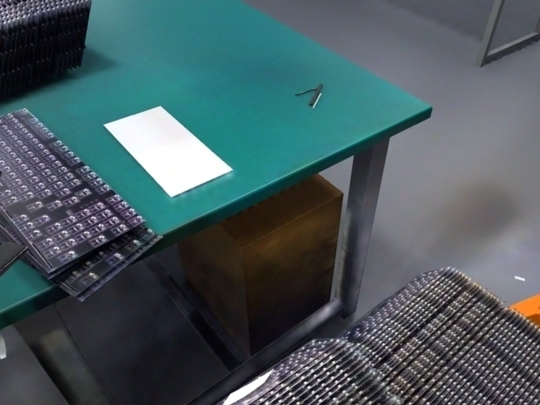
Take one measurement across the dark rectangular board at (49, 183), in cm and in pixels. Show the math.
Physical size ≈ 13.5 cm
Opposite edges: (5, 219), (80, 159)
Apparent size = √((80 - 5)² + (219 - 159)²) = 96 px
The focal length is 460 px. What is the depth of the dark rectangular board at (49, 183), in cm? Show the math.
Distance from the camera = focal length · physical size / apparent size = 460 · 13.5 / 96 = 64.7 cm
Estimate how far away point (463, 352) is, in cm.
89.6
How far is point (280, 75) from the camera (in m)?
0.97
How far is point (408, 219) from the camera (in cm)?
178.9
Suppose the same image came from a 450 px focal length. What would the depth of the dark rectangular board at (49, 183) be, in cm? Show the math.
Distance from the camera = focal length · physical size / apparent size = 450 · 13.5 / 96 = 63.3 cm
